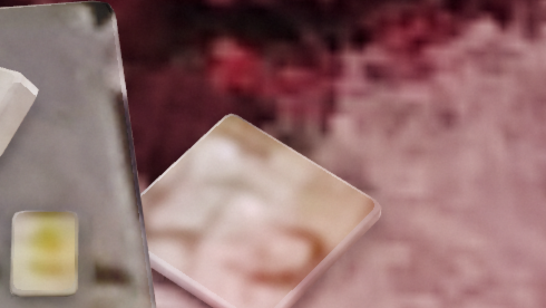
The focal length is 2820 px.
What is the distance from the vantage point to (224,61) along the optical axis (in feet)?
4.156

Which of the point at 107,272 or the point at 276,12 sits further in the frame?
the point at 276,12

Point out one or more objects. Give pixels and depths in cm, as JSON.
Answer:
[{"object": "small pale-yellow block", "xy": [54, 251], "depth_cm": 108.6}, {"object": "small square tile", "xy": [242, 218], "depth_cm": 119.6}]

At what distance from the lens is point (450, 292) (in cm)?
118.5

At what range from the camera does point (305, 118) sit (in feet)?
4.088

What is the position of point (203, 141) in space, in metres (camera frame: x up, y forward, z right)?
(0.006, 1.223, -0.030)

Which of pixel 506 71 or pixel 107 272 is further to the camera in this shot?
pixel 506 71

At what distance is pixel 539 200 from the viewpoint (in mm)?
1219

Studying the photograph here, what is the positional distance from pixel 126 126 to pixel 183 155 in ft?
0.277

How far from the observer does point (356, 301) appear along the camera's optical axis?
1.180 meters

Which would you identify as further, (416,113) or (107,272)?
(416,113)

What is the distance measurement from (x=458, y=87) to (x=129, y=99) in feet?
0.482

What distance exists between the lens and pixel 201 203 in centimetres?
120.1

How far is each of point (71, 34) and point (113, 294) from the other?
0.142m

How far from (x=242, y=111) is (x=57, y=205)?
6.40 inches

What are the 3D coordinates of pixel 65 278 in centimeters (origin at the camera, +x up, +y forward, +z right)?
(-4.7, 107.7, -7.9)

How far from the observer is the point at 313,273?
117.8 centimetres

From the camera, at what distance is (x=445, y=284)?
1.188 m
